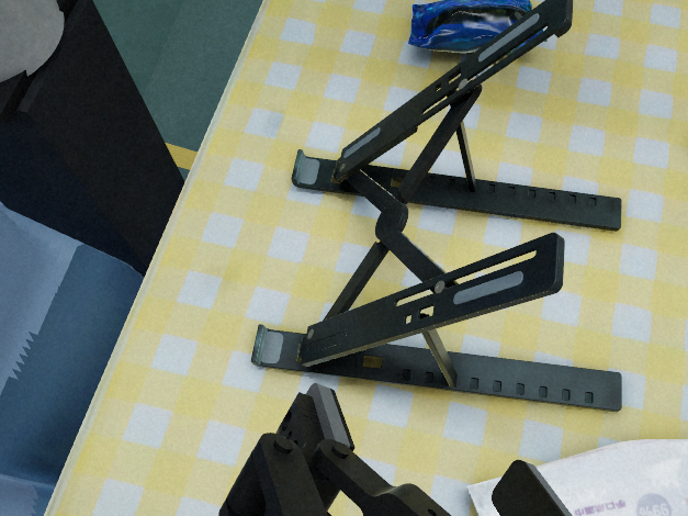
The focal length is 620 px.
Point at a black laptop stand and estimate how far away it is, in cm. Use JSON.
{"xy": [339, 347], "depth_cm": 39.8}
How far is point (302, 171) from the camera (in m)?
0.506
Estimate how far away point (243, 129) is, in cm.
53.1
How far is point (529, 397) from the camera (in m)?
0.443
